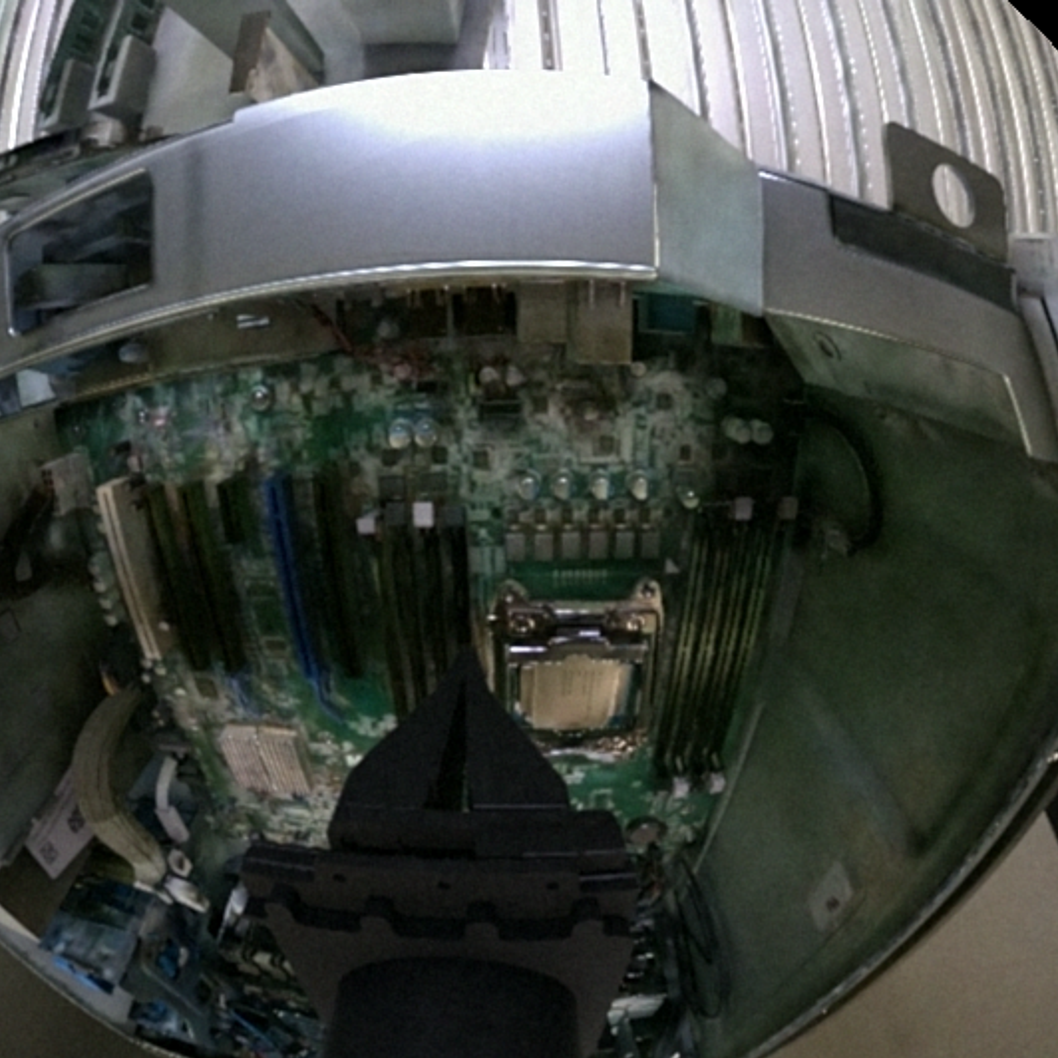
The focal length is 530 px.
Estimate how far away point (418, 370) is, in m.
0.175
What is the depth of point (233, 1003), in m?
0.238
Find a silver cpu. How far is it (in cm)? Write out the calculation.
Pixel: (605, 703)
Opposite edges: (521, 692), (629, 692)
Size in the image = 629 - 521 = 108 px
True size ~ 4.9 cm
Distance = focal length * true size / size in the image = 530 * 4.9 / 108 = 24.0 cm
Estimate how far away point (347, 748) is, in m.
0.252
